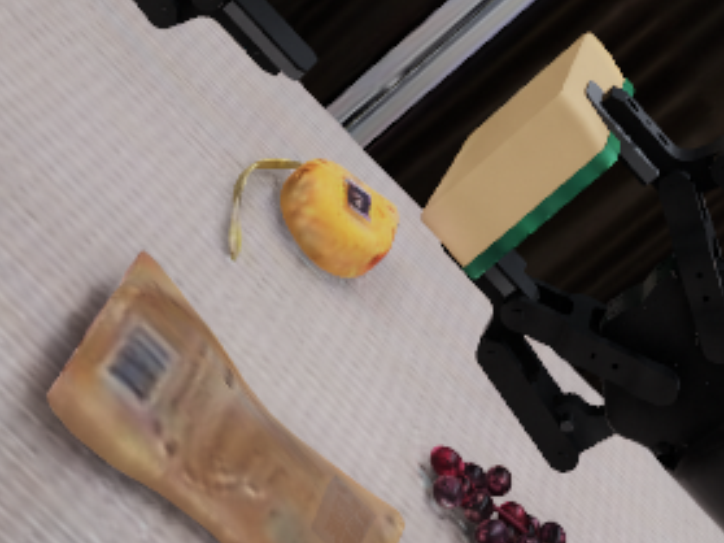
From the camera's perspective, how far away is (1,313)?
60.6 cm

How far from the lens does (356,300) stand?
2.786 ft

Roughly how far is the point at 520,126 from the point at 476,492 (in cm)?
36.2

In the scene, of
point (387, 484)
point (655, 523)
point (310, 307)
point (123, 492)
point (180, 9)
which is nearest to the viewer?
point (180, 9)

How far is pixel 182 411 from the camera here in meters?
0.606

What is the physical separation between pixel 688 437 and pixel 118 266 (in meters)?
0.310

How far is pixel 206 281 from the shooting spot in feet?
2.420

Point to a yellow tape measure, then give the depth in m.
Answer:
(367,224), 0.840 m

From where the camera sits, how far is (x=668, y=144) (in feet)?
1.546

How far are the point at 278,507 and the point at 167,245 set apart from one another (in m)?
0.170

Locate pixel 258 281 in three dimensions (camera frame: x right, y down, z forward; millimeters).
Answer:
(-56, 6, 776)

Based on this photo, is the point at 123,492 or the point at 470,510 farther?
the point at 470,510

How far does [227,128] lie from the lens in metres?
0.862

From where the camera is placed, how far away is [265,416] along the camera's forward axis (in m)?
0.669

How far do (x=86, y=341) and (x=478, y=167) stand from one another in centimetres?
20.5

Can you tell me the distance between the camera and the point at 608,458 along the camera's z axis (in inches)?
38.78

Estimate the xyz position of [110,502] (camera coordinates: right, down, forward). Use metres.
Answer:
(-0.100, 0.093, 0.582)

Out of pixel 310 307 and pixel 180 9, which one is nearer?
pixel 180 9

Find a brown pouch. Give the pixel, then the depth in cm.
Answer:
(141, 388), 59.1 cm
